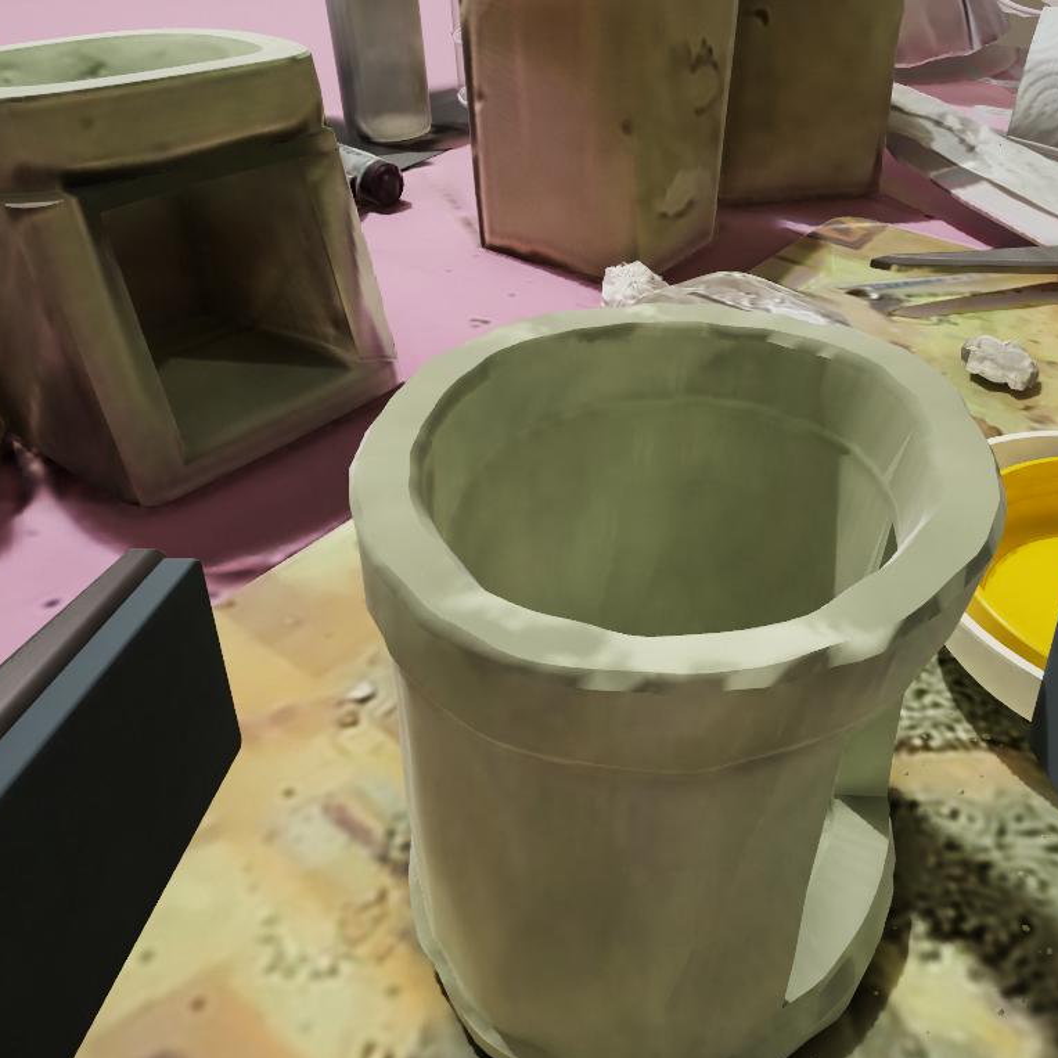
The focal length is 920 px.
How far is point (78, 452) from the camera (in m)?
0.22
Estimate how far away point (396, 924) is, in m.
0.14
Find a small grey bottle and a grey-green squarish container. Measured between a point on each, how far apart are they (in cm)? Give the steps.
Small grey bottle: pixel (367, 29), depth ≈ 41.1 cm
Grey-green squarish container: pixel (216, 267), depth ≈ 26.9 cm
Difference in the image plane ≈ 14.7 cm
Depth difference = 41.1 - 26.9 = 14.2 cm
Total distance = √(difference in the image plane² + depth difference²) = √(14.7² + 14.2²) = 20.4 cm
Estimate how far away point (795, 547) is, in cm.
13.3
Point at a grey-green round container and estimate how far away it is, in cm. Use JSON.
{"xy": [737, 499], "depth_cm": 13.6}
